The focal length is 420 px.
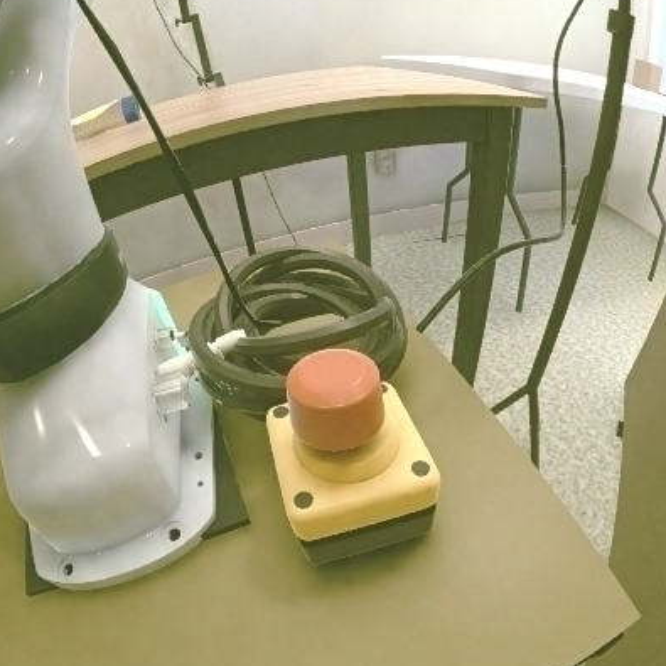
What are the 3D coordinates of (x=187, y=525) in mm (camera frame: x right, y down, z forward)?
(-87, 110, 217)

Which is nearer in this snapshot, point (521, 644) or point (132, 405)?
point (521, 644)

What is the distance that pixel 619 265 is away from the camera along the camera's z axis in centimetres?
151.7

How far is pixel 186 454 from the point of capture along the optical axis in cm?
25.8

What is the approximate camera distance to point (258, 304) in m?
0.299

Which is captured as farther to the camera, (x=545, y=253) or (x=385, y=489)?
(x=545, y=253)

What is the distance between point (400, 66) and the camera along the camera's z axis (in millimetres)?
1120

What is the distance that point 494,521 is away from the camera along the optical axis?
211 millimetres

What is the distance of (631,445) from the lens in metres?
0.763

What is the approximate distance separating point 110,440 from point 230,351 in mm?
94

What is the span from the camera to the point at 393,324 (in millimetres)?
285

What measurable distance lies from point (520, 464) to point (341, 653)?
160mm

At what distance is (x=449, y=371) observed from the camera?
31.5cm

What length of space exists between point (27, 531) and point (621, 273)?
1933mm

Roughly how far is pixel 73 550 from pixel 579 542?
0.308 meters

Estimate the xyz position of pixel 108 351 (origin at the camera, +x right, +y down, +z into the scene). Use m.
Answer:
(-0.128, 0.006, 0.217)

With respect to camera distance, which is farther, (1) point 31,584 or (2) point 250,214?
(2) point 250,214

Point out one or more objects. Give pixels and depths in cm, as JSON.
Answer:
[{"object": "emergency stop button", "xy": [351, 395], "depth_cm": 16.3}]
